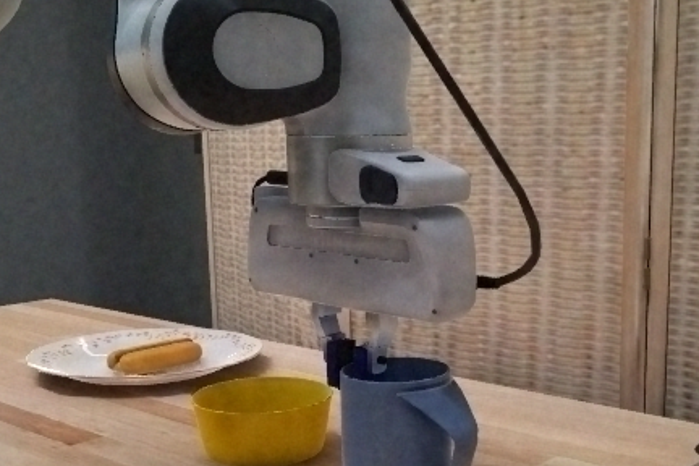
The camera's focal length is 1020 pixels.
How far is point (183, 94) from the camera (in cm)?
61.4
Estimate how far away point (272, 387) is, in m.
0.917
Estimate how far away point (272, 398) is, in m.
0.918
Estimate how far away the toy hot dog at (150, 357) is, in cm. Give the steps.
Real size ≈ 10.4 cm
Opposite edges: (108, 366), (200, 347)
Size in the image = √((200 − 108)² + (366 − 347)²) = 94 px
Distance from the camera = focal length × real size ÷ size in the image = 1020 × 10.4 ÷ 94 = 112.9 cm
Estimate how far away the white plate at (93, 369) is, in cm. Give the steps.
Real size ≈ 25.4 cm
Opposite edges: (26, 356), (253, 356)
Size in the image = 253 − 26 = 227 px
Distance from the camera = focal length × real size ÷ size in the image = 1020 × 25.4 ÷ 227 = 114.1 cm
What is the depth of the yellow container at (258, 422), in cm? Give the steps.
Real size ≈ 10.8 cm
Opposite edges: (195, 422), (328, 422)
Size in the image = 328 − 195 = 133 px
Distance from the camera = focal length × real size ÷ size in the image = 1020 × 10.8 ÷ 133 = 82.8 cm
